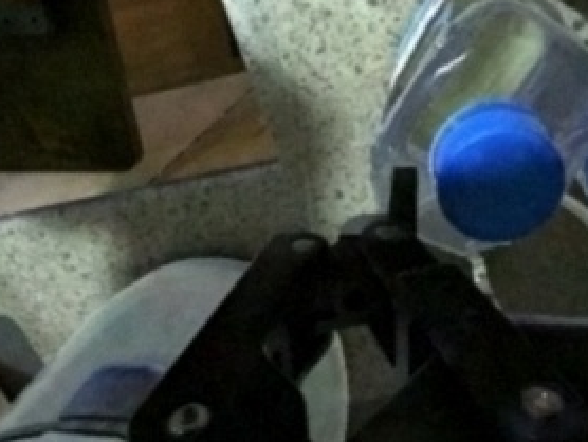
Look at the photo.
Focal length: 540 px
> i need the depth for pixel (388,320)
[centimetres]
13 cm
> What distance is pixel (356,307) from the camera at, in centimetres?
13 cm
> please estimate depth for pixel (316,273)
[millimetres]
116 mm
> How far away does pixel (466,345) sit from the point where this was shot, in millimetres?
81 mm
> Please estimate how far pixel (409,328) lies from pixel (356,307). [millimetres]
25 mm
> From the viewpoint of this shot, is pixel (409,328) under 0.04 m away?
No
